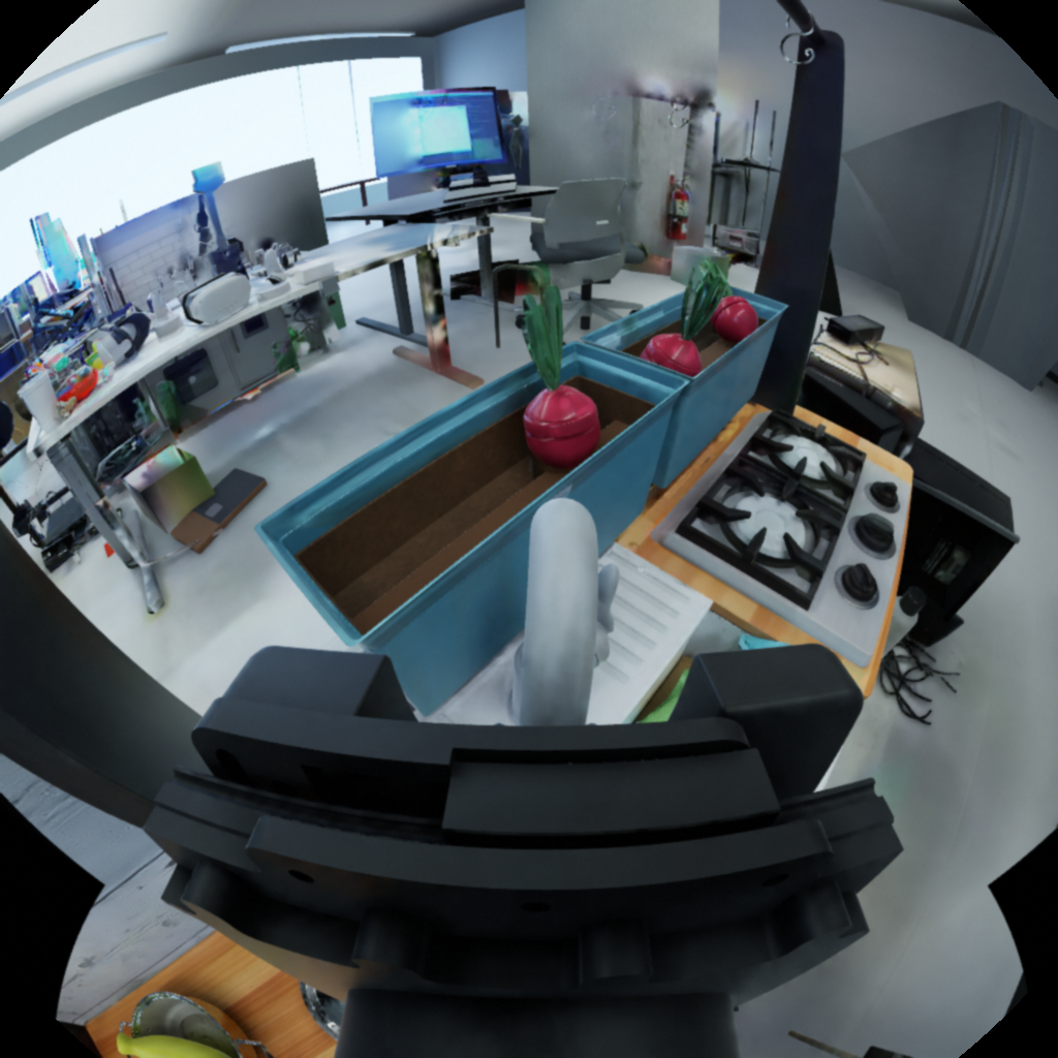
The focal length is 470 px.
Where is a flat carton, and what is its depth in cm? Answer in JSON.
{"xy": [240, 492], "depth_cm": 133.3}
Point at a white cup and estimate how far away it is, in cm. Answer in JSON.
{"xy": [40, 392], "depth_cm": 58.1}
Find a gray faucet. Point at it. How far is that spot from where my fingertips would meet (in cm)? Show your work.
Where the fingertips would meet: pixel (545, 733), depth ~ 15.3 cm
Gray faucet: pixel (567, 576), depth ~ 12.3 cm
Ahead = object depth - fingertip depth = 12.3 - 15.3 = -3.0 cm
Right of the fingertips ~ 0.5 cm
Down from the fingertips ~ -5.9 cm
Distance = sqrt(ahead**2 + right**2 + down**2) = sqrt((-3.0)**2 + 0.5**2 + (-5.9)**2) = 6.6 cm
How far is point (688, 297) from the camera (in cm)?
30.8
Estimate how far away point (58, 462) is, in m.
0.773
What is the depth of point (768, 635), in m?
0.346
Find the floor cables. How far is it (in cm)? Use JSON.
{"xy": [900, 677], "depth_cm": 83.0}
